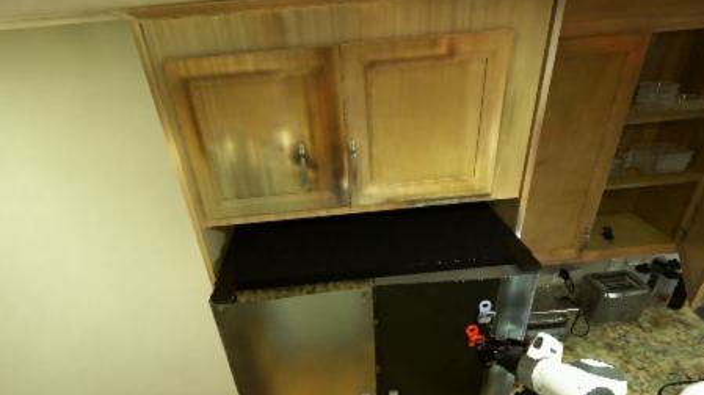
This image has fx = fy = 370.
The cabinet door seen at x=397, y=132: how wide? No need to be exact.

0.4 meters or so.

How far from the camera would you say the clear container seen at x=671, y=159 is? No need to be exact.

About 1.5 meters from the camera.

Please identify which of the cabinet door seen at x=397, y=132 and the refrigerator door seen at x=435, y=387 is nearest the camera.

The cabinet door is closer to the camera.

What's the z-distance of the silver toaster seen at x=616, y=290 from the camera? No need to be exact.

Depth: 1.8 meters.

